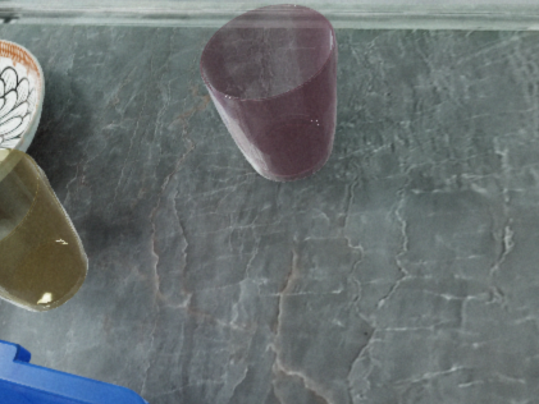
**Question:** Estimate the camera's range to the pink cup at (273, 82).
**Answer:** About 17.1 inches.

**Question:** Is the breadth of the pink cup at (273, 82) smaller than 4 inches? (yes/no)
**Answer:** Yes.

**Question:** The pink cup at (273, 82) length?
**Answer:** About 4.4 inches.

